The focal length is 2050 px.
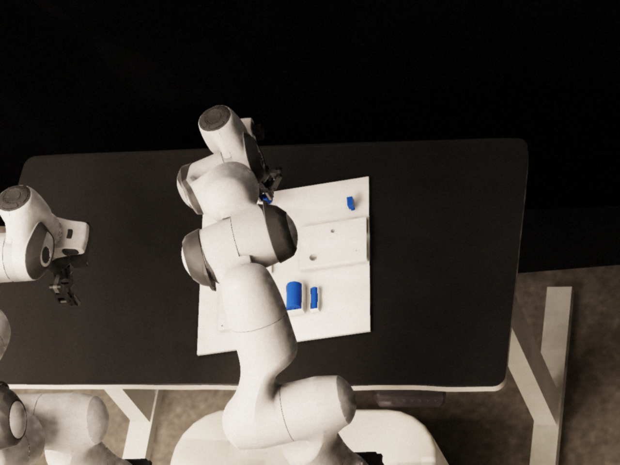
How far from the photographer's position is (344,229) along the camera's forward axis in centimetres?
440.9

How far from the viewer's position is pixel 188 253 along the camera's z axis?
3.800 m

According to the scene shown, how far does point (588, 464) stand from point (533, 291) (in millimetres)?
497

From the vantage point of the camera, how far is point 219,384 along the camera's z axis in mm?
4327

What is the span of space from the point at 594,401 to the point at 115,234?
4.018ft

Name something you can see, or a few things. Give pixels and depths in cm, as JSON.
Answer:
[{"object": "thick blue cylinder", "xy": [296, 297], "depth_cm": 433.8}]

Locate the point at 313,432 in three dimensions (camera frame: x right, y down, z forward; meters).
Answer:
(0.006, 0.372, 3.809)

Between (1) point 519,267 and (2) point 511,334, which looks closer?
(2) point 511,334

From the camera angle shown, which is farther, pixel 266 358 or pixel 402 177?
pixel 402 177

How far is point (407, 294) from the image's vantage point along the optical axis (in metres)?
4.304

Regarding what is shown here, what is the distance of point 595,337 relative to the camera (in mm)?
4998

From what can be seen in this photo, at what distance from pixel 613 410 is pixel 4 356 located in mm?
1451

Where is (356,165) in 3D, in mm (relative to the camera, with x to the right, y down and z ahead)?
(102, -146, 4510)

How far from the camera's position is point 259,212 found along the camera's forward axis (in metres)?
3.810

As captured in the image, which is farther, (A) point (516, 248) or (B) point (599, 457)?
(B) point (599, 457)

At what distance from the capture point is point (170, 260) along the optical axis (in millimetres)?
4529

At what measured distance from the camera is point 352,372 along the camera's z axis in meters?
4.246

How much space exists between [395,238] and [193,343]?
0.488m
